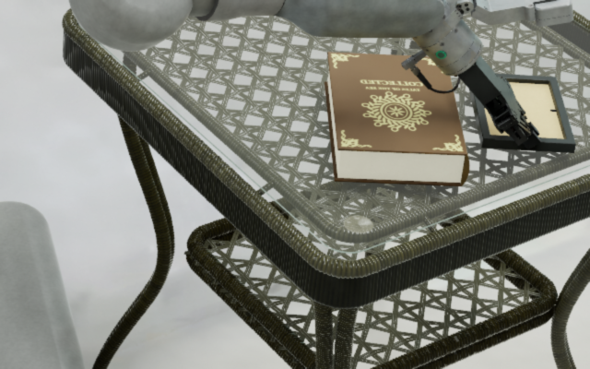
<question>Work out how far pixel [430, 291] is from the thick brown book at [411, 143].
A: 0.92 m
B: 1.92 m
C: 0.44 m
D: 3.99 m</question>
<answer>C</answer>
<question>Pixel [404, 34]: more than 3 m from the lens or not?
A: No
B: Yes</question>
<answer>A</answer>
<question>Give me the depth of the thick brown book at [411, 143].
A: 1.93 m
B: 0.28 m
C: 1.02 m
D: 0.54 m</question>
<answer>A</answer>
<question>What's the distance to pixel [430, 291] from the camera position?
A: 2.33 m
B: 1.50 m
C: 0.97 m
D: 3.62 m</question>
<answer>A</answer>
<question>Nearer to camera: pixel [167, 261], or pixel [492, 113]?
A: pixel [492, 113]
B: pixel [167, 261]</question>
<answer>A</answer>
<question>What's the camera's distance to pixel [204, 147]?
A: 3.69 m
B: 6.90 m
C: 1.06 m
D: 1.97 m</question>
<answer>D</answer>
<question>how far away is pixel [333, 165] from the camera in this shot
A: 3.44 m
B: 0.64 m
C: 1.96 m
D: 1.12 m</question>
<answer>C</answer>
